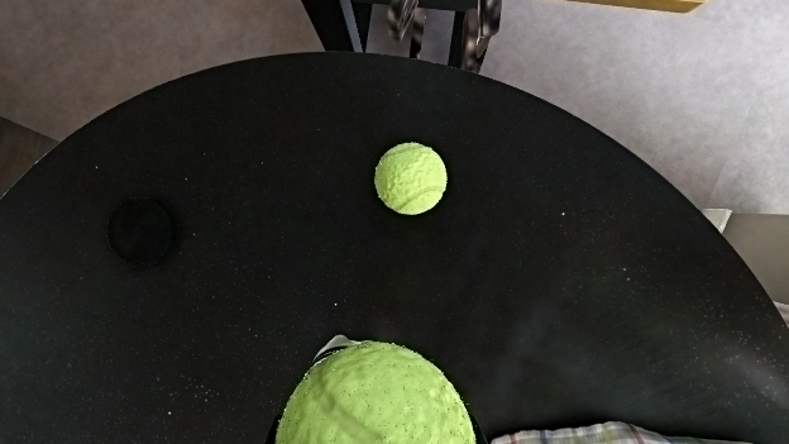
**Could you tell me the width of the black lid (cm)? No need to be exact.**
Around 8 centimetres across.

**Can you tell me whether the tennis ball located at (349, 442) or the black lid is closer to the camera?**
The tennis ball is nearer the lens.

